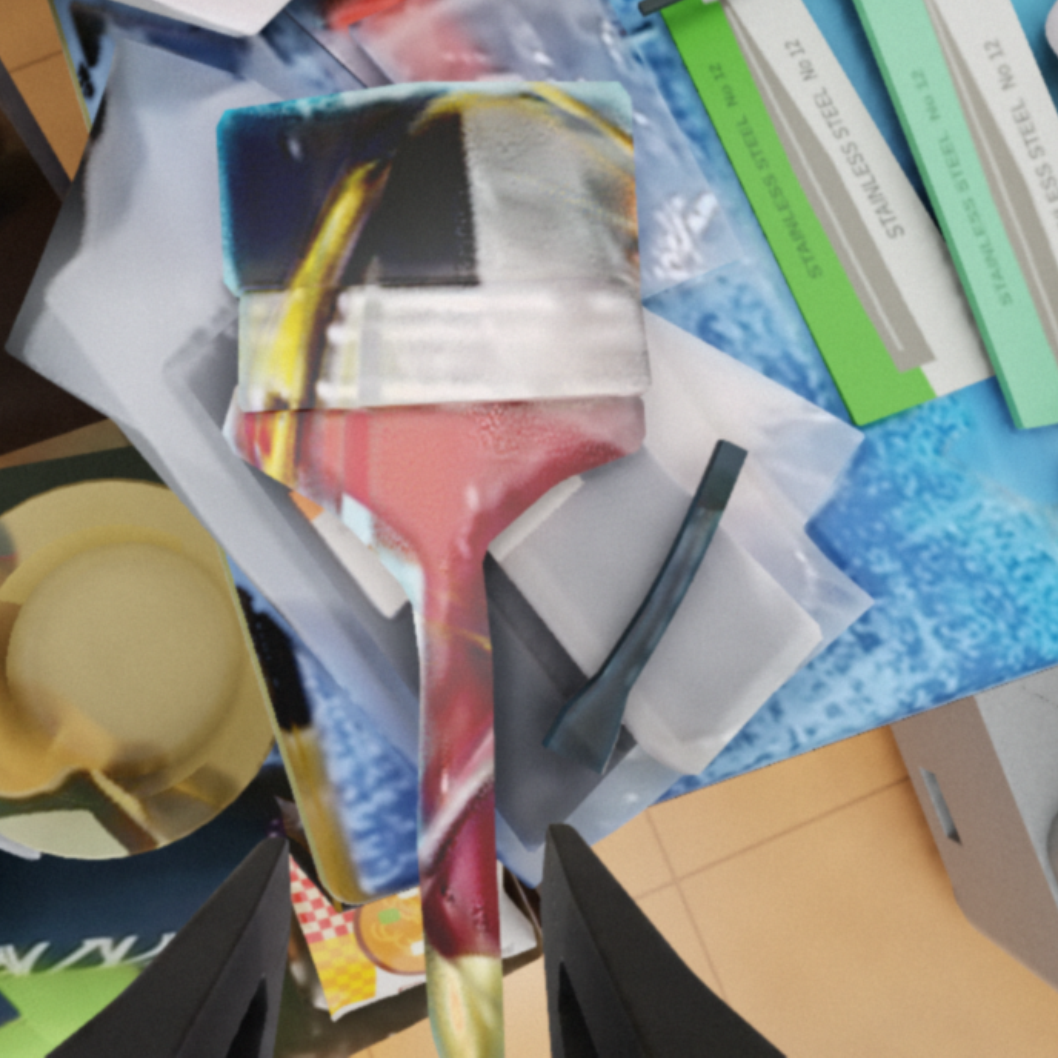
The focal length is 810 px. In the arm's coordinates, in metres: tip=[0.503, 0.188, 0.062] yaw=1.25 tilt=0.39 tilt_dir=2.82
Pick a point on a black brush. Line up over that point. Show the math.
Black brush: pixel (589, 740)
Going straight down, the gripper lands at: (424, 704)
Error right in the picture: about 0.041 m
Error up in the picture: about -0.010 m
Picture right, in the arm's axes = (cos(yaw), sin(yaw)) = (cos(1.25), sin(1.25)) = (0.315, 0.949)
Picture up, in the arm's axes = (-sin(yaw), cos(yaw)) = (-0.949, 0.315)
Move = error right * picture right + error up * picture up = 0.041 * (0.315, 0.949) + (-0.010) * (-0.949, 0.315) = (0.022, 0.036) m
Goal = tip + move = (0.503, 0.188) + (0.022, 0.036) = (0.525, 0.224) m
Length of the move = sqrt(0.022^2 + 0.036^2) = 0.042 m
Lined up before the move (within 0.02 m)? 0.042 >= 0.02, so no
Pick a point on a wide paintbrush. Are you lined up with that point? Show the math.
Wide paintbrush: pixel (466, 363)
Going straight down, the gripper lands at: (424, 704)
Error right in the picture: about 0.009 m
Error up in the picture: about 0.082 m
Picture right, in the arm's axes = (cos(yaw), sin(yaw)) = (cos(1.25), sin(1.25)) = (0.315, 0.949)
Picture up, in the arm's axes = (-sin(yaw), cos(yaw)) = (-0.949, 0.315)
Move = error right * picture right + error up * picture up = 0.009 * (0.315, 0.949) + 0.082 * (-0.949, 0.315) = (-0.075, 0.034) m
Goal = tip + move = (0.503, 0.188) + (-0.075, 0.034) = (0.428, 0.222) m
Length of the move = sqrt((-0.075)^2 + 0.034^2) = 0.082 m
Lined up (within 0.02 m)? 0.082 >= 0.02, so no
